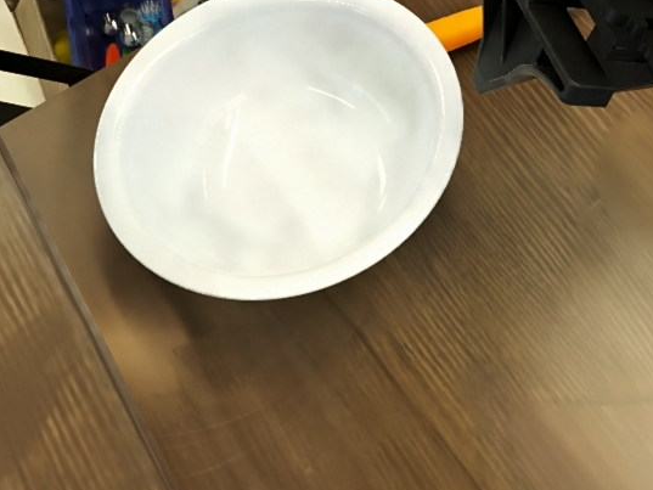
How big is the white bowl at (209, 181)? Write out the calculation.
Real span ~ 20.7 cm
Edges: (109, 223), (447, 54)
Apparent span = sqrt((447 - 109)**2 + (223 - 54)**2) = 378 px
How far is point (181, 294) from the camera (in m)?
0.56
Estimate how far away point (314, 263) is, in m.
0.55
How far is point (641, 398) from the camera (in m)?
0.50
